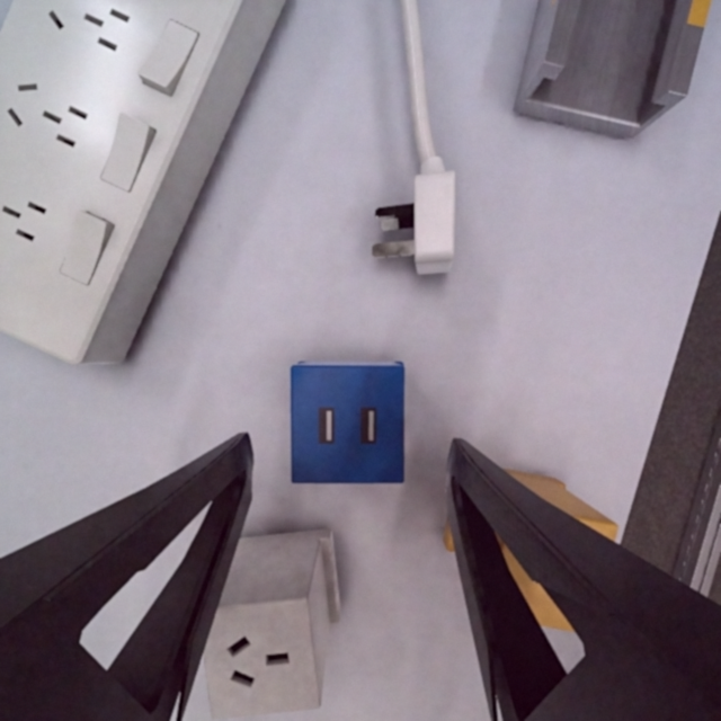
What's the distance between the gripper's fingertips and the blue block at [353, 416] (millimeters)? 15 millimeters
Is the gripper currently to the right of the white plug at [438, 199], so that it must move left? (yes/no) No
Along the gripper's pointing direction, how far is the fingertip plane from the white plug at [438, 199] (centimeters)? 5.7 centimeters
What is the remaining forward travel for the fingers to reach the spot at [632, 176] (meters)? 0.107 meters
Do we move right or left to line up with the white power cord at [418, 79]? Right
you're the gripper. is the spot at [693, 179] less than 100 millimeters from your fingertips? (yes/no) No
